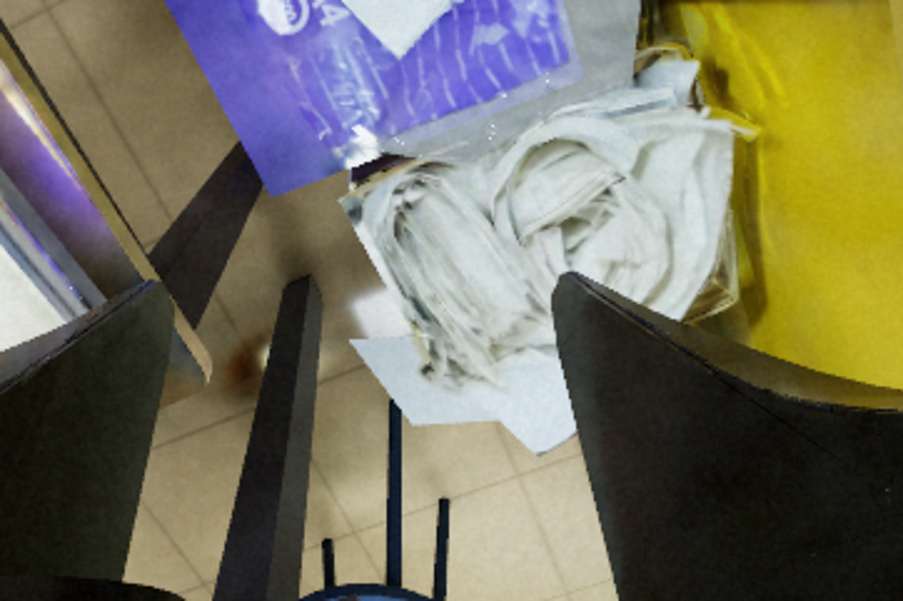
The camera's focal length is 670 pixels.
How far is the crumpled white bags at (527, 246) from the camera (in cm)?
62.1
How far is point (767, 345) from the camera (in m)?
0.881
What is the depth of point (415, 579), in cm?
148.9
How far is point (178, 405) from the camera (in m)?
1.273
